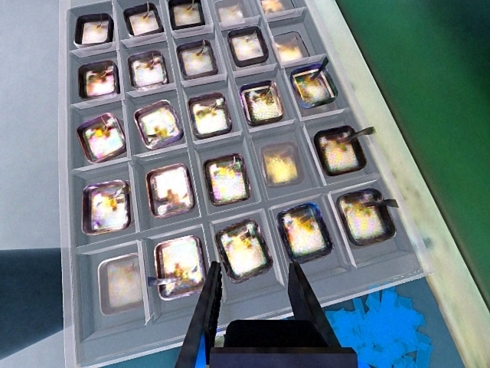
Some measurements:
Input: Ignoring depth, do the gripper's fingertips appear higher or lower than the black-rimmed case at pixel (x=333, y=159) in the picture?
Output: lower
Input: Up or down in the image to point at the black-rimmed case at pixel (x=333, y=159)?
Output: up
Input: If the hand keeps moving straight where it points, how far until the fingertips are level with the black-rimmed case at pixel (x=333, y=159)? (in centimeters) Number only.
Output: 7.1
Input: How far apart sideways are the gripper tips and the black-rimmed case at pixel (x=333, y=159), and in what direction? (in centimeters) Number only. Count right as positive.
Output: +7.8
